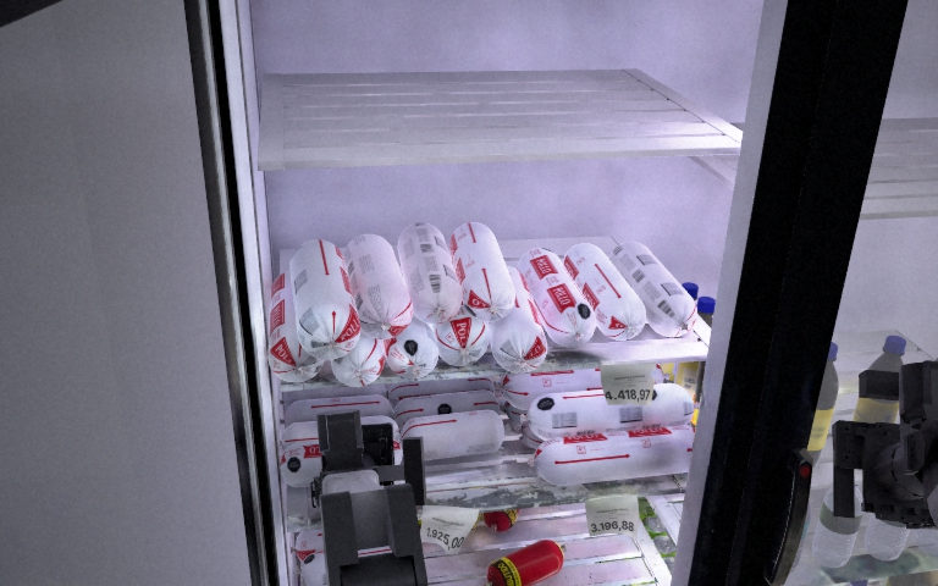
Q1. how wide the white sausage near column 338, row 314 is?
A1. around 7 centimeters

